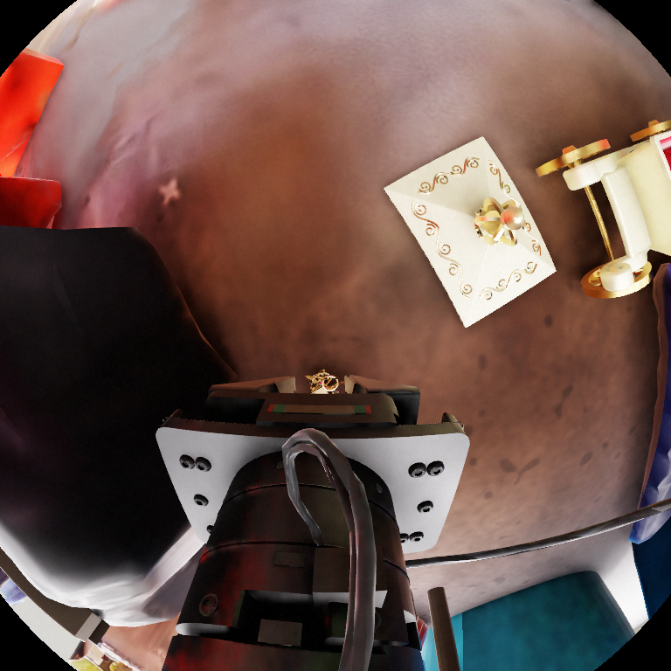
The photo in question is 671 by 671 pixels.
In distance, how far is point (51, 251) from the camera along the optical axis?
86mm

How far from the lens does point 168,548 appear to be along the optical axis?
0.344 feet

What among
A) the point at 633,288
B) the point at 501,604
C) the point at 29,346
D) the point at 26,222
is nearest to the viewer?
the point at 29,346

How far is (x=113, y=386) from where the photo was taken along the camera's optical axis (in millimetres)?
106

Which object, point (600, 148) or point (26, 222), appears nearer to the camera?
point (600, 148)

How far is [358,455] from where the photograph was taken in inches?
3.18

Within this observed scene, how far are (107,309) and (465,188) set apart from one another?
0.20 meters

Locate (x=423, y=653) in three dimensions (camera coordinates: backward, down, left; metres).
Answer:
(-0.252, 0.516, -0.142)

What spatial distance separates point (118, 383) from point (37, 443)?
53 millimetres

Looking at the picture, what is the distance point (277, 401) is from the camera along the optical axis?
9.7 cm

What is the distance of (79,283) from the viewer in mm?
102

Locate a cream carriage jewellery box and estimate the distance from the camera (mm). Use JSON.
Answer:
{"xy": [626, 178], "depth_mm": 86}

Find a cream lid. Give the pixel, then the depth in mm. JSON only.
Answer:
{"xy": [487, 257], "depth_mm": 142}

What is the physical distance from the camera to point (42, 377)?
7.3 centimetres

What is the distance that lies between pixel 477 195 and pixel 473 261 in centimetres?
3.8

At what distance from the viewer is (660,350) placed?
12.7 centimetres

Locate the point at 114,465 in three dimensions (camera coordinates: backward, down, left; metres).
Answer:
(-0.091, 0.056, 0.094)

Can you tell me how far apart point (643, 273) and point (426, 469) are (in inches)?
6.58
